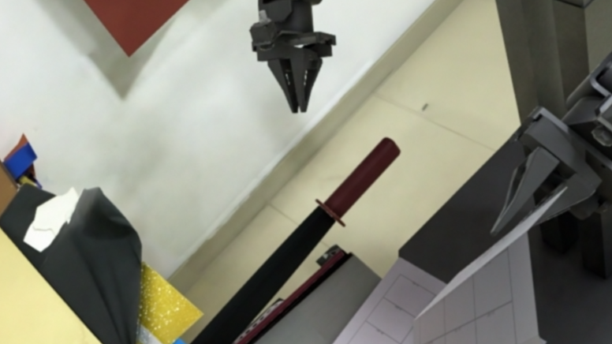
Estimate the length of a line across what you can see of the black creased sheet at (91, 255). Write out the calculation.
Real size ~ 15.9 cm
Endpoints: (53, 289), (129, 222)
Apparent size = sqrt((129 - 53)**2 + (289 - 222)**2) = 101 px
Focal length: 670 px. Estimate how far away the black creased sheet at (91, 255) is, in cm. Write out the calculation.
Depth = focal length * real size / apparent size = 670 * 15.9 / 101 = 105.5 cm
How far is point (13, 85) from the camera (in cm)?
143.0
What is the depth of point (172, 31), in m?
1.618
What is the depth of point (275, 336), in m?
0.925
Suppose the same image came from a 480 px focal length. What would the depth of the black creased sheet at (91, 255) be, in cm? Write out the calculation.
Depth = focal length * real size / apparent size = 480 * 15.9 / 101 = 75.6 cm
